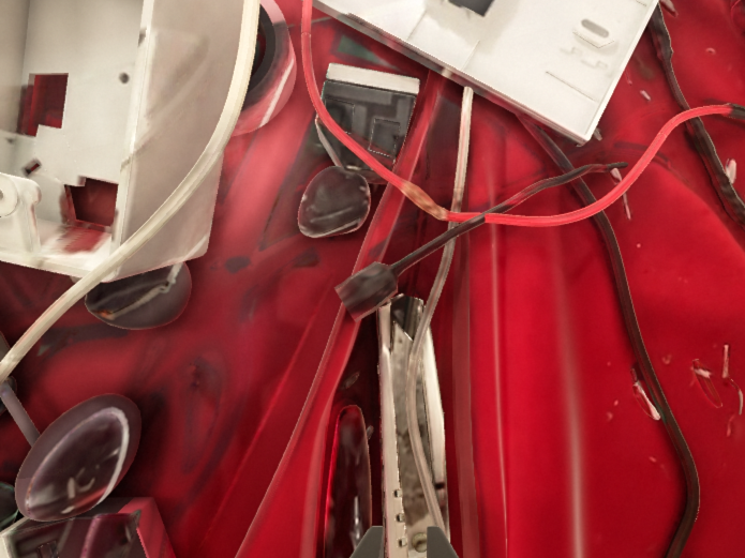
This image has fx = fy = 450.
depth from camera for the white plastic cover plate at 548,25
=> The camera sees the white plastic cover plate at 548,25 at a depth of 17.7 cm.
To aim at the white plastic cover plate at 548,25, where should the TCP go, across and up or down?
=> To line the gripper up with the white plastic cover plate at 548,25, it should move 5.5 cm to the right and 14.4 cm up.
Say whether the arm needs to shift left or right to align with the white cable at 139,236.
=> To bring the tool in line with the white cable at 139,236, nudge it left.
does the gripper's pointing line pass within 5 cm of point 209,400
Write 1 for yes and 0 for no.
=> 0
